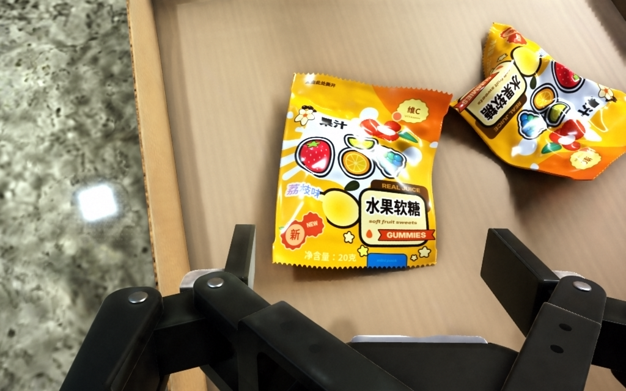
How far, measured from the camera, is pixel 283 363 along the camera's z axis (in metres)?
0.084

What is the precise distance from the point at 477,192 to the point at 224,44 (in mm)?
180

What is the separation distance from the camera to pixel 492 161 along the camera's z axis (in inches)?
9.76

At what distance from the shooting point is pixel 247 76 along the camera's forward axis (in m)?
0.262

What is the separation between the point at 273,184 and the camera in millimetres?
238

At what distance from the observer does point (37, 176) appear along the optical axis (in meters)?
0.237

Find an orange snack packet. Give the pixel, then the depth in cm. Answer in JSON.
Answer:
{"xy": [327, 162], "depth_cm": 21.9}

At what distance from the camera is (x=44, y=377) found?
7.98 inches

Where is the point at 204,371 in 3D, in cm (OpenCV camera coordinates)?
(-3.0, 4.9, 11.7)

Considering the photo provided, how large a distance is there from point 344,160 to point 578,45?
0.188 metres

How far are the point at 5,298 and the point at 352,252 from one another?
178mm

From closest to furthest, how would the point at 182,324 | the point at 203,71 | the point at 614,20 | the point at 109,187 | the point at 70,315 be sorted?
the point at 182,324 → the point at 70,315 → the point at 109,187 → the point at 203,71 → the point at 614,20

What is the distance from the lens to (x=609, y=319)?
113 millimetres

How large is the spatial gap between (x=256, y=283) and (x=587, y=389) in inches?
6.81

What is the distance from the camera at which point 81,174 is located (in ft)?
0.783

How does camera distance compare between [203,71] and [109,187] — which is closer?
[109,187]

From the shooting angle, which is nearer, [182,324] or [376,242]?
[182,324]

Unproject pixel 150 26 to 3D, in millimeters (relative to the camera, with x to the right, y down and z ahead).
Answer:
(-100, -103, 258)
